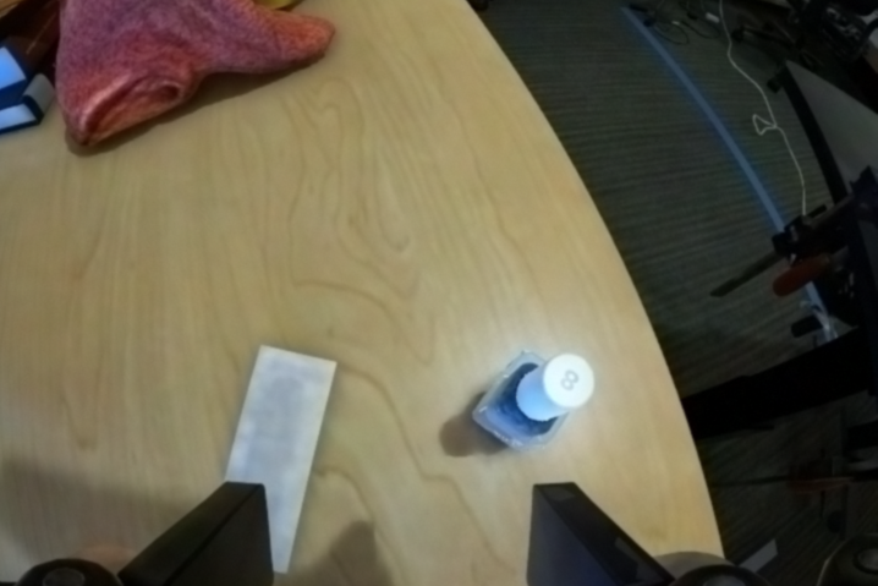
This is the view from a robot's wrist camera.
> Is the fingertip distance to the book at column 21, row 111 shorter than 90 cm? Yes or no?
Yes.
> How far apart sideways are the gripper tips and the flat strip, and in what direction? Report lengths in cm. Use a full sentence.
The lateral offset of the flat strip from the gripper fingertips is 5.9 cm to the left.
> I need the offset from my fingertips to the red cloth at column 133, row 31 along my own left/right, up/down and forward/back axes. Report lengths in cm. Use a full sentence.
The arm brings its fingertips to the red cloth by translating the gripper 14.8 cm to the left, 19.2 cm up and 9.7 cm forward.
